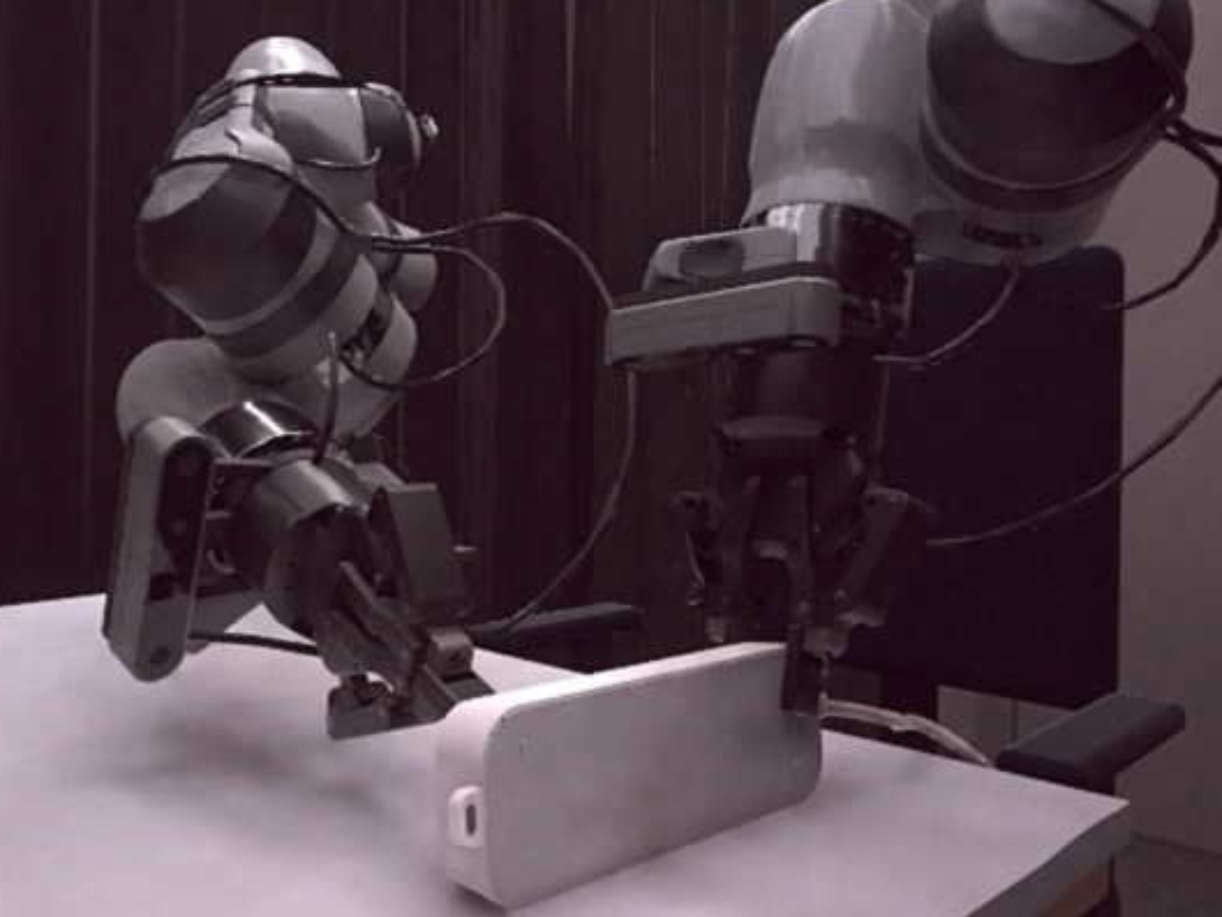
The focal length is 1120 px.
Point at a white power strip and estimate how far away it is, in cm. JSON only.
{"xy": [532, 828], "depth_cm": 39.8}
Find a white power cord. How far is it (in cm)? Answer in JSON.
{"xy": [964, 749], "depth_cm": 57.2}
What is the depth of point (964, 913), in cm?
39.5
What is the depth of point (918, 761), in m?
0.569
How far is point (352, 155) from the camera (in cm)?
80.5
